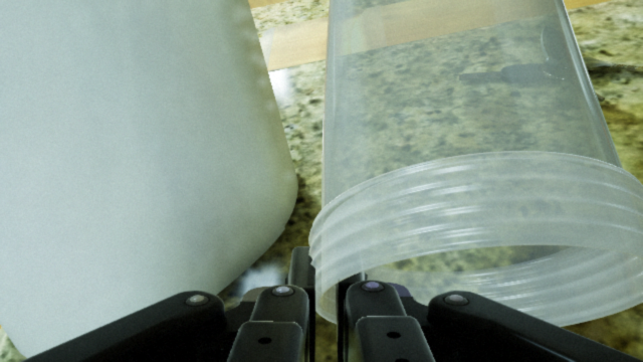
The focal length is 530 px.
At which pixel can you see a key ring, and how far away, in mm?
[590, 62], 345 mm

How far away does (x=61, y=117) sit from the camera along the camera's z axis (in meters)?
0.191

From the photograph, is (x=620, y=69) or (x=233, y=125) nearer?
(x=233, y=125)

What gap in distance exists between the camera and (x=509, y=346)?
0.340 ft

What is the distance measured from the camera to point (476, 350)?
118mm

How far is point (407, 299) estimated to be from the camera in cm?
13.1

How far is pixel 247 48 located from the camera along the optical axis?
24.2 cm

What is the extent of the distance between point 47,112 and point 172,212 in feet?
0.211

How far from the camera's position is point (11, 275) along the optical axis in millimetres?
221

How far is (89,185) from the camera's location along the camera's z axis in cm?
20.7

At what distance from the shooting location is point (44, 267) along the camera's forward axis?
0.721ft

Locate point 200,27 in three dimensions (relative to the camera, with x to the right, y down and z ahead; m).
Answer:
(-0.048, -0.060, 0.210)

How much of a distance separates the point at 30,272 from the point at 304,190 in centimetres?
14.9

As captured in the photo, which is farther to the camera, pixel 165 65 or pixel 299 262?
pixel 165 65

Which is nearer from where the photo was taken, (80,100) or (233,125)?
(80,100)

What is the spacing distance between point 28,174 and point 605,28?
1.267 ft

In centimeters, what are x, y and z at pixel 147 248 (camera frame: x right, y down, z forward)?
(-7.6, 2.9, 23.1)

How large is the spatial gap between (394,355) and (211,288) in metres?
0.187
